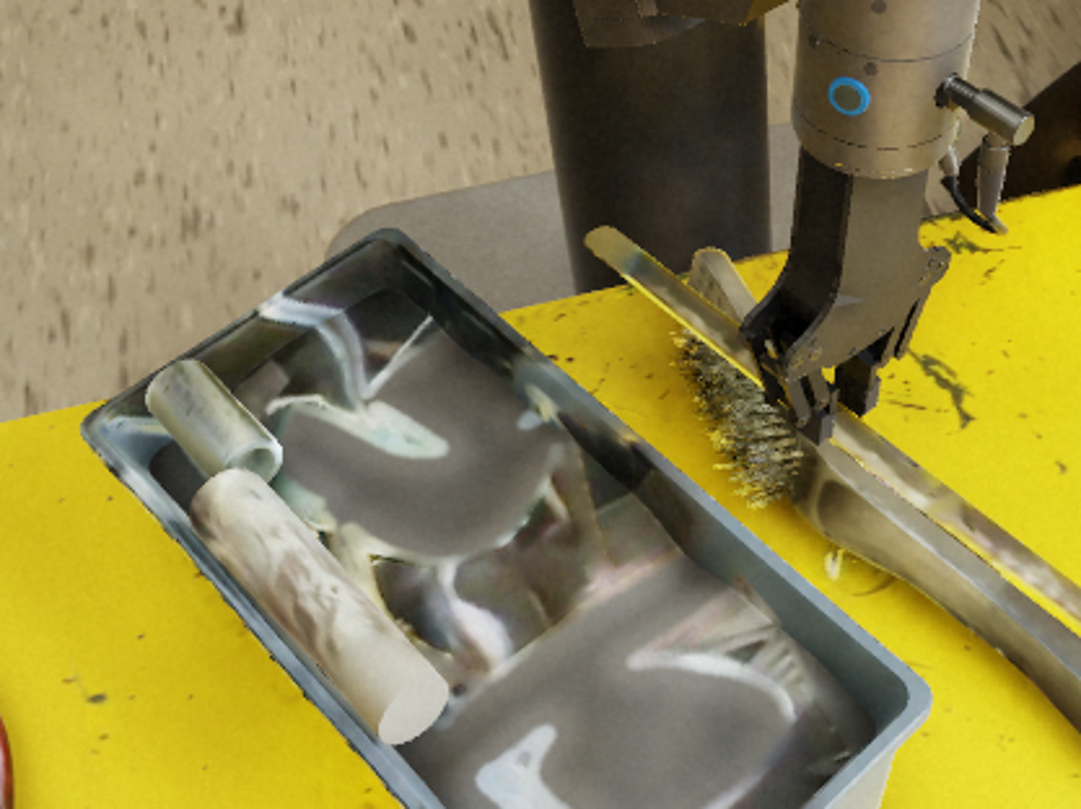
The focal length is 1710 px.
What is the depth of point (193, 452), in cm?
70.2
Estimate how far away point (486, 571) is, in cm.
69.0
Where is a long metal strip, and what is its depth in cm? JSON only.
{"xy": [1079, 615], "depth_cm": 62.1}
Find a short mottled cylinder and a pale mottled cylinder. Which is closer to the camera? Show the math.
Short mottled cylinder: pixel (182, 408), depth ≈ 70.6 cm
Pale mottled cylinder: pixel (327, 631), depth ≈ 63.1 cm
Compare the depths: 63.1 < 70.6
Closer to the camera: pale mottled cylinder
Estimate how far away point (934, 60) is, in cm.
53.3
